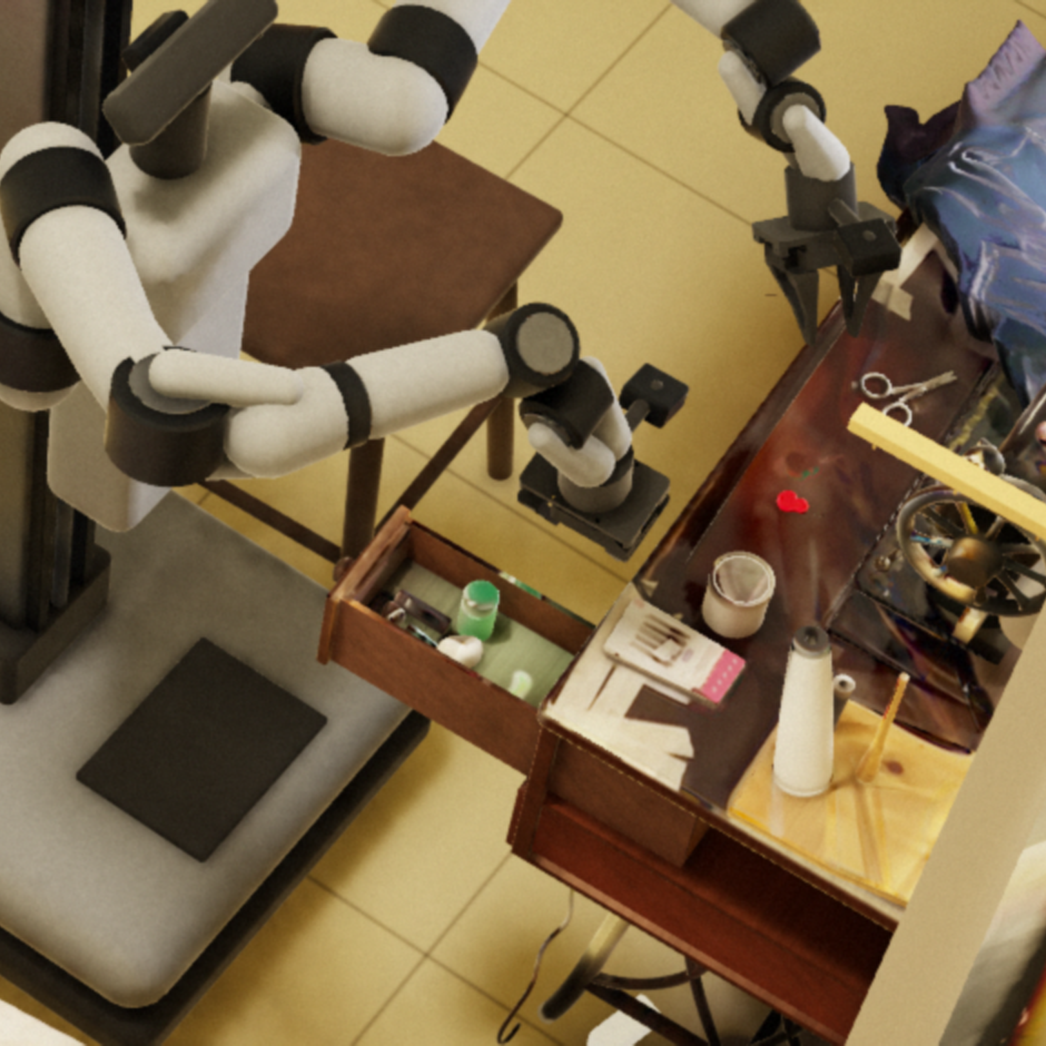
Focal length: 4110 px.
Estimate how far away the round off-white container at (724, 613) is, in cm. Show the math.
Physical size ≈ 4.8 cm
Edge pixels: (703, 608), (760, 624)
Size in the image = √((760 - 703)² + (624 - 608)²) = 59 px
Depth = focal length · physical size / size in the image = 4110 · 4.8 / 59 = 334.4 cm
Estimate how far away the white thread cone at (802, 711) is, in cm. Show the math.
Physical size ≈ 4.1 cm
Edge pixels: (780, 711), (833, 711)
Size in the image = 833 - 780 = 53 px
Depth = focal length · physical size / size in the image = 4110 · 4.1 / 53 = 317.9 cm
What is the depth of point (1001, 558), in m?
3.171
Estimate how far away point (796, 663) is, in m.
3.140
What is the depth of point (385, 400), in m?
2.973
